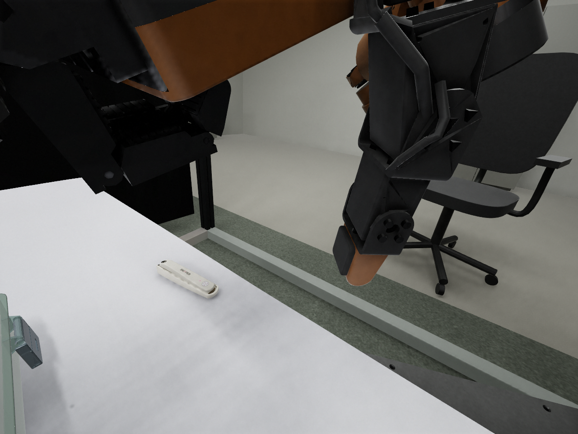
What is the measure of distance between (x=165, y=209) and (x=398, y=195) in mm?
1502

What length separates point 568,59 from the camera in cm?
107.4

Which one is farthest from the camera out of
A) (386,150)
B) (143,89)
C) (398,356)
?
(398,356)

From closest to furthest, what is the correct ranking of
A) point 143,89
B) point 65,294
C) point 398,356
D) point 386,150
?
1. point 143,89
2. point 386,150
3. point 65,294
4. point 398,356

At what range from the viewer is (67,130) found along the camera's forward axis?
98 millimetres

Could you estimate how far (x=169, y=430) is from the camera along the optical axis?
0.435ft

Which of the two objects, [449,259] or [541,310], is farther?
[449,259]

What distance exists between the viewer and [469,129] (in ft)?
0.27

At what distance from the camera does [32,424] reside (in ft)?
0.43

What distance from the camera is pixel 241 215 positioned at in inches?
71.94

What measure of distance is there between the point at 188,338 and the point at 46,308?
0.12m

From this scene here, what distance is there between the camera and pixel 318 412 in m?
0.15

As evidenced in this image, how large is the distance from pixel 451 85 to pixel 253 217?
177.6 cm

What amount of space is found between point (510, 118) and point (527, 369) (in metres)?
1.16

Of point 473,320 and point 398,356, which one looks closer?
point 398,356

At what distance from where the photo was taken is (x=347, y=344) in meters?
0.19

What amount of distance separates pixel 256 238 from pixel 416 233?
1.04 meters

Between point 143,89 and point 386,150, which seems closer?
point 143,89

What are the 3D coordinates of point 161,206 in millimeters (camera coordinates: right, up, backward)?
(-729, 61, -1370)

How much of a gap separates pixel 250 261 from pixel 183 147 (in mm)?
1237

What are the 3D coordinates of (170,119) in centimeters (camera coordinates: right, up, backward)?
(-7.3, 6.0, -14.8)

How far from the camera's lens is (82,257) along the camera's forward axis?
0.26m

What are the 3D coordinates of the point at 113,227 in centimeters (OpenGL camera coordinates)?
(-23.2, -1.3, -31.6)
